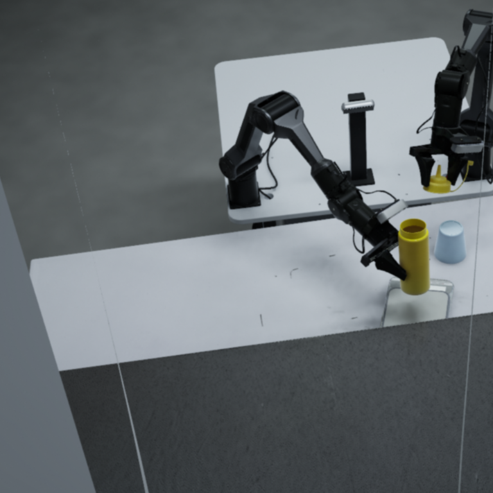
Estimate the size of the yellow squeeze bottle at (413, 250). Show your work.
True size: about 16.8 cm
Opposite edges: (412, 218), (415, 295)
Apparent size = sqrt((415 - 412)^2 + (295 - 218)^2) = 77 px
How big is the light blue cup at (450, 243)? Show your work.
True size: about 10.2 cm
Opposite edges: (450, 220), (450, 263)
Apparent size = 263 - 220 = 43 px
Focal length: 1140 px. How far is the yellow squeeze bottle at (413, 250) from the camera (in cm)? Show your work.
Distance from the camera = focal length * true size / apparent size = 1140 * 16.8 / 77 = 248.7 cm
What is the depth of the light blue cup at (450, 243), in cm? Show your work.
Distance from the camera = focal length * true size / apparent size = 1140 * 10.2 / 43 = 270.4 cm
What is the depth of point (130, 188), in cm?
415.0
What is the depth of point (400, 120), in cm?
308.5
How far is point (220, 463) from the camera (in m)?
2.177
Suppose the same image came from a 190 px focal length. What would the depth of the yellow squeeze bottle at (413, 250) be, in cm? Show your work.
Distance from the camera = focal length * true size / apparent size = 190 * 16.8 / 77 = 41.5 cm
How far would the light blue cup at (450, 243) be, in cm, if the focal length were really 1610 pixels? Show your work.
Distance from the camera = focal length * true size / apparent size = 1610 * 10.2 / 43 = 381.9 cm
